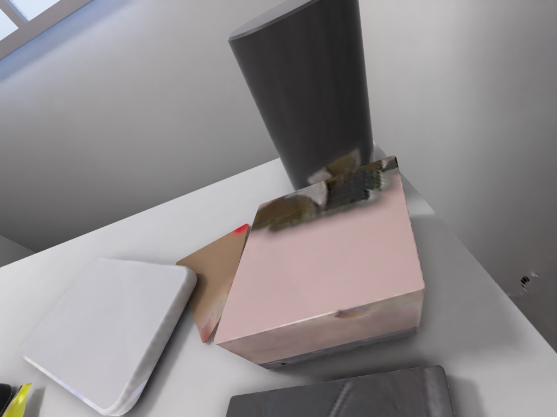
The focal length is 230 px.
Q: I need to know if the light grey rectangular slab at x=99, y=314 is closer than 90 mm to the camera.
A: no
Q: Of the surface at x=363, y=329 and the surface at x=169, y=81, which has the smaller depth?
A: the surface at x=363, y=329
Q: Give me the range from the camera to the yellow note at x=19, y=405.
A: 125 mm
Q: Is the surface at x=326, y=157 less than 190 mm out from the lens?
A: yes
Q: What's the depth of the pale pink box at x=294, y=306 in this frame?
A: 69 mm
Q: Give me the direct distance from the yellow note at x=19, y=405 to the surface at x=199, y=65.
A: 1213 mm
